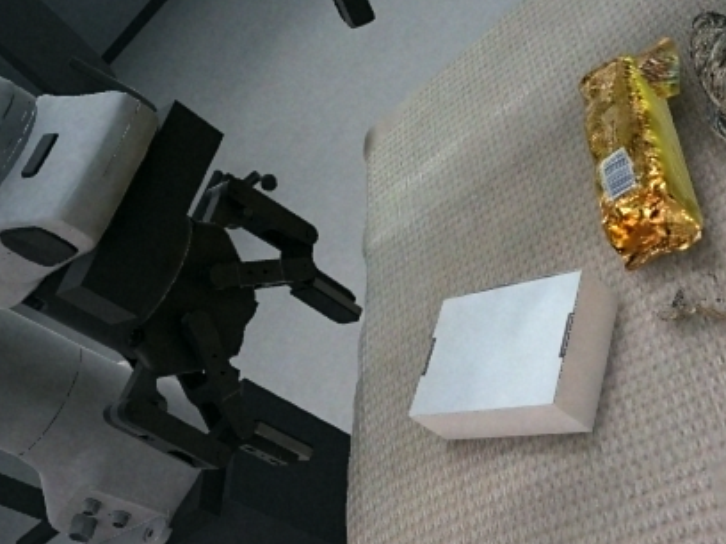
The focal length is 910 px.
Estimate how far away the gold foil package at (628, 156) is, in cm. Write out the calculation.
Physical size ≈ 5.7 cm
Endpoints: (594, 162), (681, 149)
Apparent size = √((681 - 594)² + (162 - 149)²) = 88 px
Distance = focal length · physical size / apparent size = 910 · 5.7 / 88 = 58.9 cm
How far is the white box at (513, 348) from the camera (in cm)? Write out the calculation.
Physical size ≈ 10.3 cm
Endpoints: (510, 282), (518, 435)
Apparent size = √((518 - 510)² + (435 - 282)²) = 153 px
Distance = focal length · physical size / apparent size = 910 · 10.3 / 153 = 61.3 cm
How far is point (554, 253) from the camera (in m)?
0.666
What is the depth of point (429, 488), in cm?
63.2
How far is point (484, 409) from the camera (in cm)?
57.0
